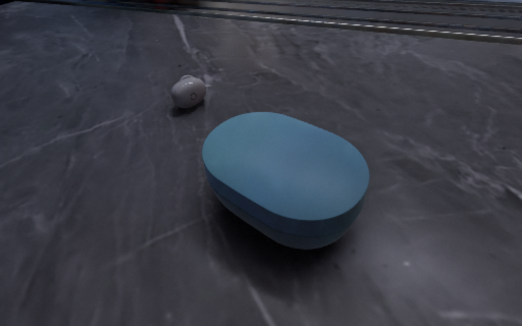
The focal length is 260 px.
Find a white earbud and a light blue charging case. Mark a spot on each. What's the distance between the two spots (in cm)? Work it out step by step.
White earbud: at (195, 92), depth ≈ 15.0 cm
Light blue charging case: at (258, 168), depth ≈ 8.0 cm
Gap in the image plane ≈ 5.7 cm
Depth gap = 15.0 − 8.0 = 7.0 cm
Distance = √(gap in the image plane² + depth gap²) = √(5.7² + 7.0²) = 9.0 cm
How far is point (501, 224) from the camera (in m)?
0.091
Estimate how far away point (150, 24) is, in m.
0.275
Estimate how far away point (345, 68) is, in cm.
17.6
